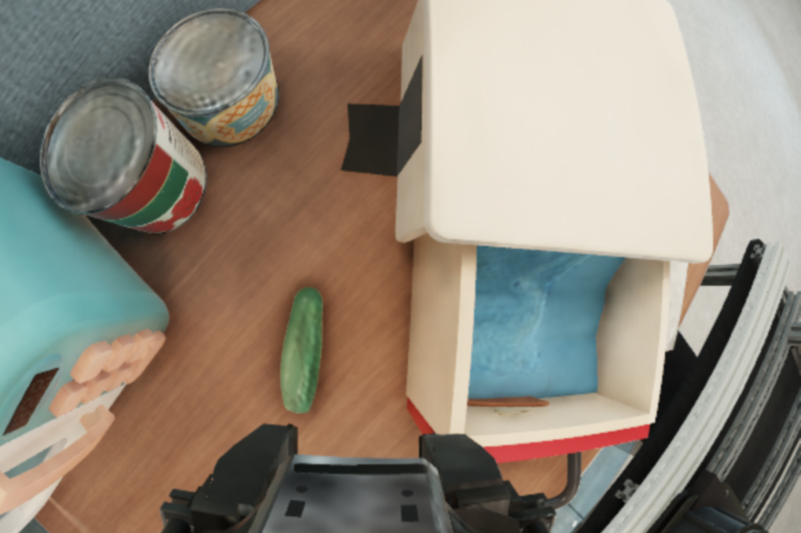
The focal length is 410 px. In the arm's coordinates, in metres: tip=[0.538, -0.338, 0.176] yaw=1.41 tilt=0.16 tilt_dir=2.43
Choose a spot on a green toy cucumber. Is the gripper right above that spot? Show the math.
Green toy cucumber: pixel (304, 382)
Going straight down, the gripper lands at: (343, 378)
Error right in the picture ≈ -0.022 m
Error up in the picture ≈ 0.003 m
Picture right, in the arm's axes = (cos(yaw), sin(yaw)) = (cos(1.41), sin(1.41)) = (0.160, 0.987)
Picture up, in the arm's axes = (-sin(yaw), cos(yaw)) = (-0.987, 0.160)
Move = error right · picture right + error up · picture up = -0.022 · (0.160, 0.987) + 0.003 · (-0.987, 0.160) = (-0.006, -0.021) m
Goal = tip + move = (0.538, -0.338) + (-0.006, -0.021) = (0.532, -0.359) m
Distance to move = √((-0.006)² + (-0.021)²) = 0.022 m
Lined up (within 0.02 m)? 0.022 ≥ 0.02, so no
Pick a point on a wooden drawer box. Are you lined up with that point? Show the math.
Wooden drawer box: pixel (595, 92)
Going straight down, the gripper lands at: (343, 378)
Error right in the picture ≈ 0.102 m
Error up in the picture ≈ 0.136 m
Picture right, in the arm's axes = (cos(yaw), sin(yaw)) = (cos(1.41), sin(1.41)) = (0.160, 0.987)
Picture up, in the arm's axes = (-sin(yaw), cos(yaw)) = (-0.987, 0.160)
Move = error right · picture right + error up · picture up = 0.102 · (0.160, 0.987) + 0.136 · (-0.987, 0.160) = (-0.118, 0.122) m
Goal = tip + move = (0.538, -0.338) + (-0.118, 0.122) = (0.420, -0.216) m
Distance to move = √((-0.118)² + 0.122²) = 0.170 m
Lined up (within 0.02 m)? 0.170 ≥ 0.02, so no
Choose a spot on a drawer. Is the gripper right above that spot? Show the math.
Drawer: pixel (443, 331)
Going straight down, the gripper lands at: (343, 378)
Error right in the picture ≈ 0.040 m
Error up in the picture ≈ 0.036 m
Picture right, in the arm's axes = (cos(yaw), sin(yaw)) = (cos(1.41), sin(1.41)) = (0.160, 0.987)
Picture up, in the arm's axes = (-sin(yaw), cos(yaw)) = (-0.987, 0.160)
Move = error right · picture right + error up · picture up = 0.040 · (0.160, 0.987) + 0.036 · (-0.987, 0.160) = (-0.029, 0.045) m
Goal = tip + move = (0.538, -0.338) + (-0.029, 0.045) = (0.509, -0.293) m
Distance to move = √((-0.029)² + 0.045²) = 0.054 m
Lined up (within 0.02 m)? 0.054 ≥ 0.02, so no
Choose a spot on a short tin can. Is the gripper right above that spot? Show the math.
Short tin can: pixel (227, 54)
Going straight down, the gripper lands at: (343, 378)
Error right in the picture ≈ -0.063 m
Error up in the picture ≈ 0.172 m
Picture right, in the arm's axes = (cos(yaw), sin(yaw)) = (cos(1.41), sin(1.41)) = (0.160, 0.987)
Picture up, in the arm's axes = (-sin(yaw), cos(yaw)) = (-0.987, 0.160)
Move = error right · picture right + error up · picture up = -0.063 · (0.160, 0.987) + 0.172 · (-0.987, 0.160) = (-0.180, -0.035) m
Goal = tip + move = (0.538, -0.338) + (-0.180, -0.035) = (0.358, -0.373) m
Distance to move = √((-0.180)² + (-0.035)²) = 0.183 m
Lined up (within 0.02 m)? 0.183 ≥ 0.02, so no
